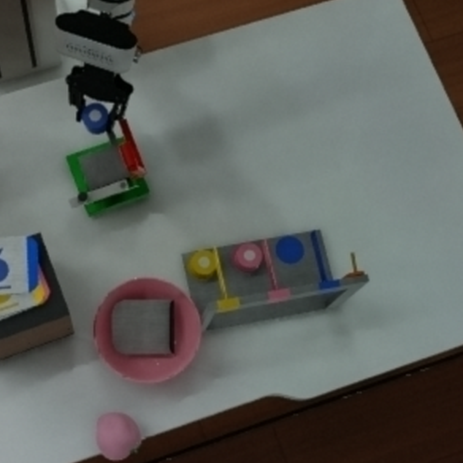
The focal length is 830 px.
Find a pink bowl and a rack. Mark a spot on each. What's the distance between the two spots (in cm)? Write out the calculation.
Pink bowl: at (167, 368), depth ≈ 119.0 cm
Rack: at (295, 283), depth ≈ 124.6 cm
Offset across the image ≈ 22.8 cm
Depth offset = 124.6 - 119.0 = 5.6 cm
Total distance = √(offset across the image² + depth offset²) = √(22.8² + 5.6²) = 23.5 cm
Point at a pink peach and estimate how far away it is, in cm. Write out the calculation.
Location: (113, 425)
Edges: (118, 412), (118, 459)
Apparent size = 459 - 412 = 47 px
Physical size ≈ 6.3 cm
Depth = focal length × physical size / apparent size = 830 × 6.3 / 47 = 111.3 cm
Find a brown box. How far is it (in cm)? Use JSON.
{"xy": [45, 322], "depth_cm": 108.6}
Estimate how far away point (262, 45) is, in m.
1.36
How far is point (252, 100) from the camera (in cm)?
133.0
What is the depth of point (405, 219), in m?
1.29
